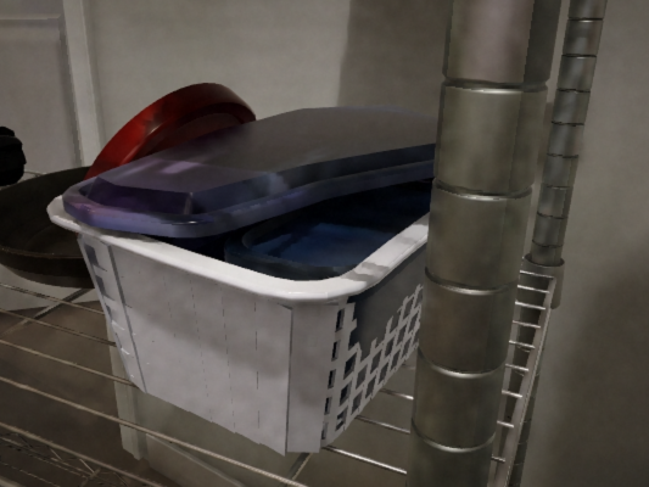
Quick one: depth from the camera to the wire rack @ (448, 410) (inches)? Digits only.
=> 6.9
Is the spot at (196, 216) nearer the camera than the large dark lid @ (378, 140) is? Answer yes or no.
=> yes
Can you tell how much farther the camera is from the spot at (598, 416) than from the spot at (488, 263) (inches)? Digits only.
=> 21.4
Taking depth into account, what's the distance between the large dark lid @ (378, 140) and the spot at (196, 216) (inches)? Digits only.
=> 6.1
